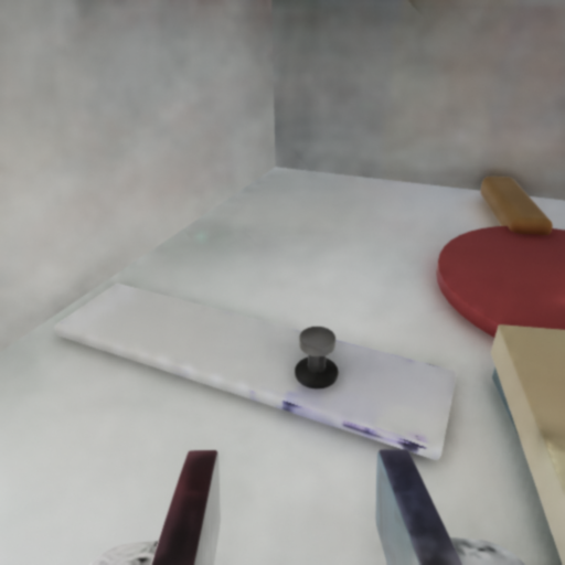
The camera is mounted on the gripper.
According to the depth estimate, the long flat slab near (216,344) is 23.1 centimetres from the camera.
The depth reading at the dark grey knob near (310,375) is 20.4 centimetres.
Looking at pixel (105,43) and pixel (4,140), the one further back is pixel (105,43).
